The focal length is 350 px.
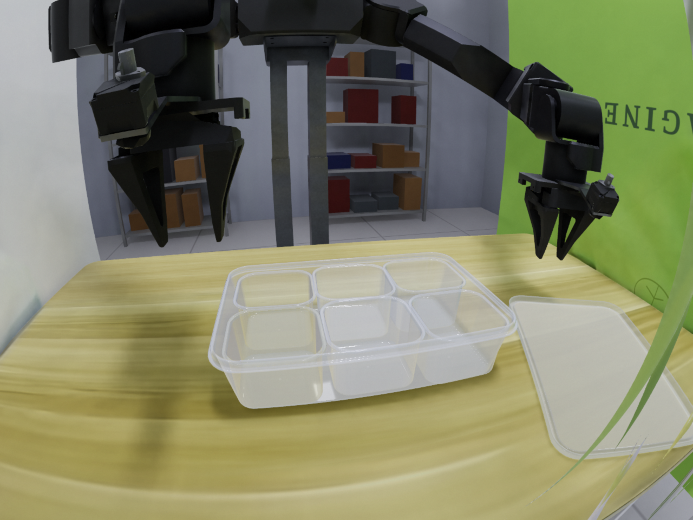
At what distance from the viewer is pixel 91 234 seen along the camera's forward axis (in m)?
0.644

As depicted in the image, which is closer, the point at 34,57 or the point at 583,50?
the point at 34,57

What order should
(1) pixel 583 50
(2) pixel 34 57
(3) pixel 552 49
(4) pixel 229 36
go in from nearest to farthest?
(4) pixel 229 36 → (2) pixel 34 57 → (1) pixel 583 50 → (3) pixel 552 49

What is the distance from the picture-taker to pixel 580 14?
46.1 cm

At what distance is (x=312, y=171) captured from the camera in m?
0.850

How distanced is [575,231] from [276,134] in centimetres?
68.2

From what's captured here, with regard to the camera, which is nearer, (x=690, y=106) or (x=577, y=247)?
(x=690, y=106)

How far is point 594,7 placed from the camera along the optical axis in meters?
0.423

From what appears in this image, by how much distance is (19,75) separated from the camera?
33.3 centimetres

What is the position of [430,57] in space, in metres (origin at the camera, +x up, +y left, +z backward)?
(0.419, -0.175, -0.630)

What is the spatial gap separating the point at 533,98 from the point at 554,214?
0.161m

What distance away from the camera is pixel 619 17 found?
14.88 inches

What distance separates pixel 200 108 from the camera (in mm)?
187

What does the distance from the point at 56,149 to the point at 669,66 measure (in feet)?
3.518

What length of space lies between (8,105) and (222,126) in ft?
1.612

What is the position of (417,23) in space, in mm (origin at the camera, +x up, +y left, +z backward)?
(487, -146, -600)

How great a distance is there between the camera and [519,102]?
19.59 inches

